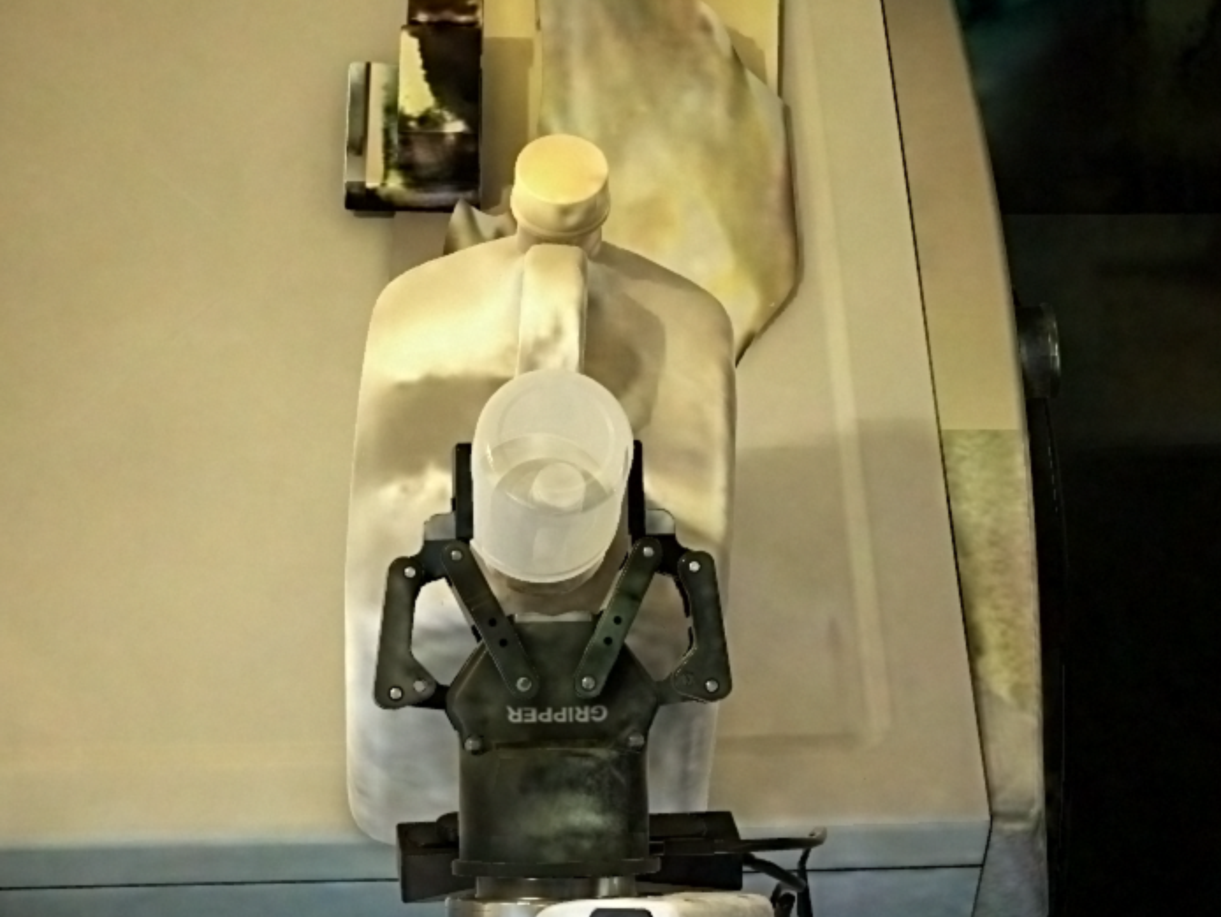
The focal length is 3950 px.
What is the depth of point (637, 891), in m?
1.576
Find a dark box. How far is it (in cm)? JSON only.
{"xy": [435, 97], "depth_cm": 196.1}
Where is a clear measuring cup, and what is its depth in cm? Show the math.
Pixel: (553, 437)
Endpoints: (471, 474), (627, 477)
Apparent size = sqrt((627 - 471)^2 + (477 - 474)^2) = 156 px
Physical size ≈ 6.2 cm
Distance from the camera = focal length * physical size / apparent size = 3950 * 6.2 / 156 = 157.0 cm
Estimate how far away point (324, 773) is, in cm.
177.2
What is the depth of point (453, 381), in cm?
165.9
